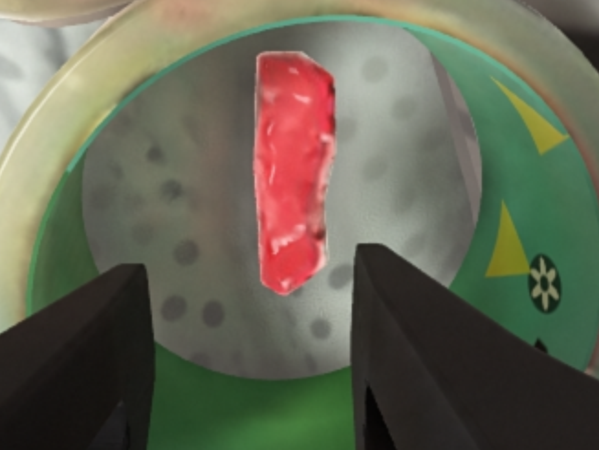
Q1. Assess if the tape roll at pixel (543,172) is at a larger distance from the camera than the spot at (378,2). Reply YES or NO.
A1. YES

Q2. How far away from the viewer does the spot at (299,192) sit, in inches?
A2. 5.5

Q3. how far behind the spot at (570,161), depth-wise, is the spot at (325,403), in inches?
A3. 1.8

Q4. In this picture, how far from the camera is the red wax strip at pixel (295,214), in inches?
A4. 5.5

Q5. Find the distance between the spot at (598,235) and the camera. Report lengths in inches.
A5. 4.1

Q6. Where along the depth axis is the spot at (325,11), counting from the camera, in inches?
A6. 3.5

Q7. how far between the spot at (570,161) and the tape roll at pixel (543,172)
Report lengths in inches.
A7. 0.6

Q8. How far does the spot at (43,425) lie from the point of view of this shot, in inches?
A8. 2.0

